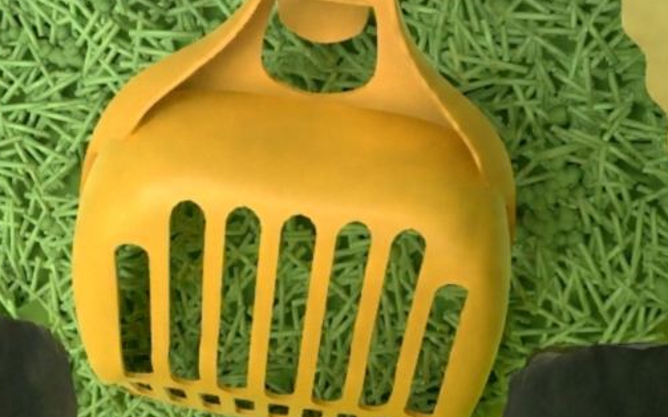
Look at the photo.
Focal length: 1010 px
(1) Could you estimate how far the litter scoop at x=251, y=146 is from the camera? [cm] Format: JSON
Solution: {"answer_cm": 19.9}
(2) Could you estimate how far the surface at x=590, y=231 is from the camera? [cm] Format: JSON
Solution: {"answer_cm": 24.0}
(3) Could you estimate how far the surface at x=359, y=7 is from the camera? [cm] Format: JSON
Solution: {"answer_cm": 21.5}
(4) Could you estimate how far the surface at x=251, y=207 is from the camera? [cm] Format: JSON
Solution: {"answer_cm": 19.5}
